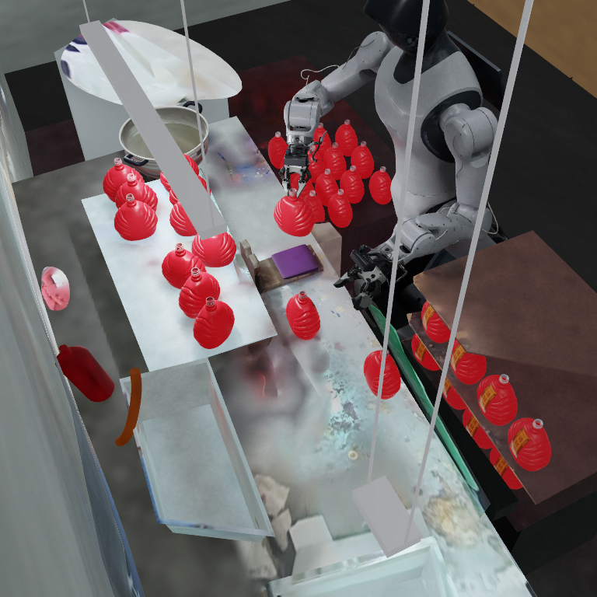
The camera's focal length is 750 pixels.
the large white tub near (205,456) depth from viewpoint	2.01 meters
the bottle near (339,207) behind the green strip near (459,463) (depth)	1.04 meters
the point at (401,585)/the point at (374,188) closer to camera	the point at (401,585)
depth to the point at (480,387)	2.04 meters
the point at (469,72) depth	2.11 meters
